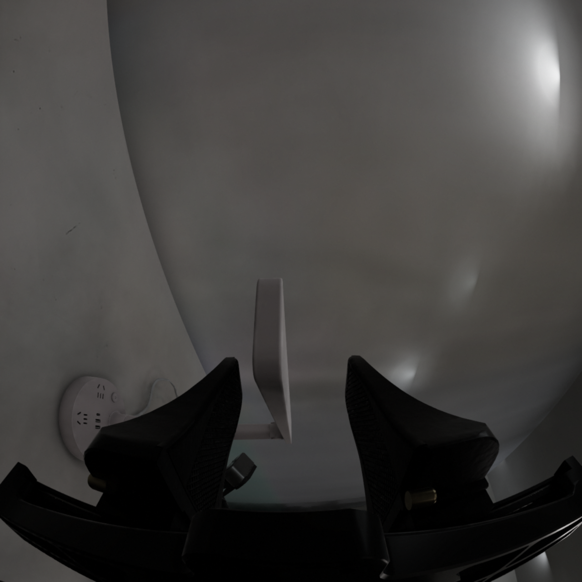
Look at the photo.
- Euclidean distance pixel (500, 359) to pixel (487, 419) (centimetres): 60.1
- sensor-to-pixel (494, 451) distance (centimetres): 4.6
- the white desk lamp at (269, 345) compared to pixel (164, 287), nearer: white desk lamp at (269, 345)
